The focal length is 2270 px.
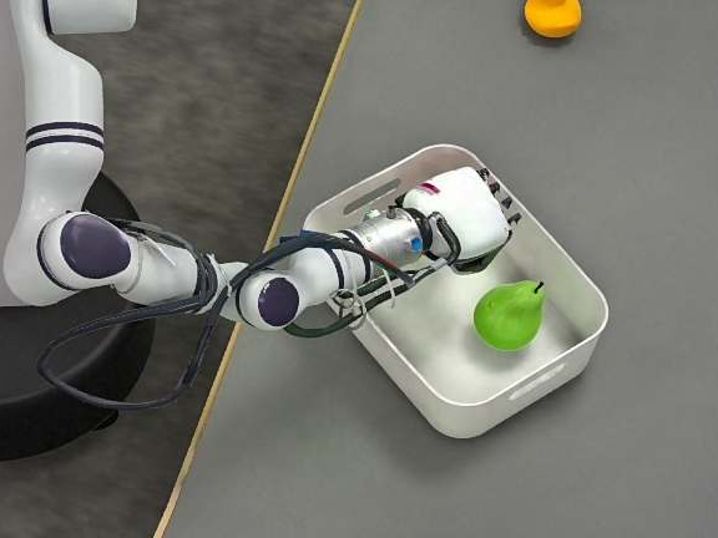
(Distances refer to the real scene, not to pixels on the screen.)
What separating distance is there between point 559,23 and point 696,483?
57.9 centimetres

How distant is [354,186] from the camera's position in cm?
239.4

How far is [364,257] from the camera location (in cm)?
213.1

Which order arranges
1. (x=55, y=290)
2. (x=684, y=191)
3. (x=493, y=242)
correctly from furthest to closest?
(x=684, y=191) → (x=493, y=242) → (x=55, y=290)

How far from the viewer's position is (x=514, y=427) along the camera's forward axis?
2347 mm

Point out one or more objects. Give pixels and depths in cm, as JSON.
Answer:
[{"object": "green pear", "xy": [501, 326], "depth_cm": 234.6}]

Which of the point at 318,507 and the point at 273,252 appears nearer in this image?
the point at 273,252

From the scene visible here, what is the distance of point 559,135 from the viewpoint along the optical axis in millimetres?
2550

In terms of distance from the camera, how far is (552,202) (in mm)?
2500

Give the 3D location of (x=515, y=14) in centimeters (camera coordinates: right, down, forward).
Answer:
(18.2, -29.6, 264.1)

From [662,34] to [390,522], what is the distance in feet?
2.32

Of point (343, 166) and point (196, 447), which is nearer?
point (196, 447)

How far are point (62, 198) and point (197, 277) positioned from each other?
0.14 m

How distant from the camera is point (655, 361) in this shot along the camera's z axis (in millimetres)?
2395

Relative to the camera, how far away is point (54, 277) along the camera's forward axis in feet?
6.61

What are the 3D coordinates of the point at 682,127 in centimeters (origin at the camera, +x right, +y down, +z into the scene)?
(36.4, -15.9, 256.1)

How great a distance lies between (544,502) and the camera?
7.550 ft

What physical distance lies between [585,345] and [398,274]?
0.849 feet
